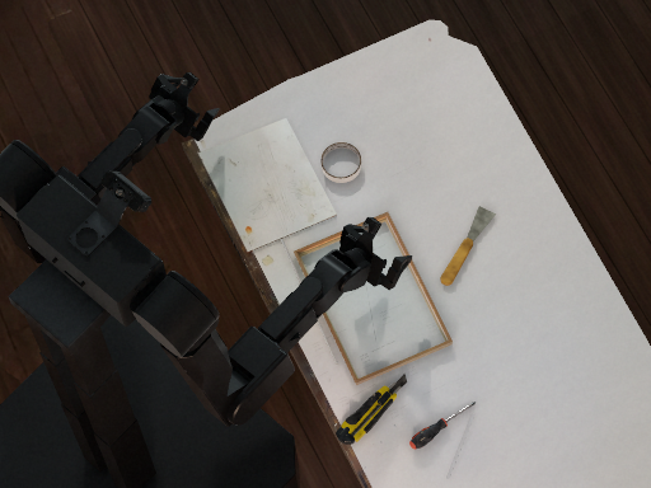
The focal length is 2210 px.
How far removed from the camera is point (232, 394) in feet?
13.761

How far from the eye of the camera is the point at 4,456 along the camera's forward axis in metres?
4.892

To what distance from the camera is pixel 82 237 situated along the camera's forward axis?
12.946 ft

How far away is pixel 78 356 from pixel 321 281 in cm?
51.3

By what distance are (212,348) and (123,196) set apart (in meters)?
0.330

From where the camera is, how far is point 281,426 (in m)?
4.894

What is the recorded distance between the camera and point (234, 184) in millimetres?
4622

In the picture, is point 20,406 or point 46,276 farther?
point 20,406

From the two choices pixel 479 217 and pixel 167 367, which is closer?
pixel 479 217

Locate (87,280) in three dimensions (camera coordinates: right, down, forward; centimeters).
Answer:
(-42.4, 6.4, 393.6)

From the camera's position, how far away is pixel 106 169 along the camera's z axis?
4421mm

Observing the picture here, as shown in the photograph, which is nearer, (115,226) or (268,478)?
(115,226)

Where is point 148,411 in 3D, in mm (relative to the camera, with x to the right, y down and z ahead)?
(-394, 372, 4922)

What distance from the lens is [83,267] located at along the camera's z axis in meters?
3.922

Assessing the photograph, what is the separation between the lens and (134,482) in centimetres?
478.1

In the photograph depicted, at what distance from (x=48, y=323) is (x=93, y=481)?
3.063 feet

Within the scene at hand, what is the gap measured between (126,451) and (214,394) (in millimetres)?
541

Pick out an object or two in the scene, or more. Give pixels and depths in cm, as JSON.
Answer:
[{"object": "white stained board", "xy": [271, 197], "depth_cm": 460.7}, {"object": "white masking tape roll", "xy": [345, 144], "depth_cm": 463.2}]
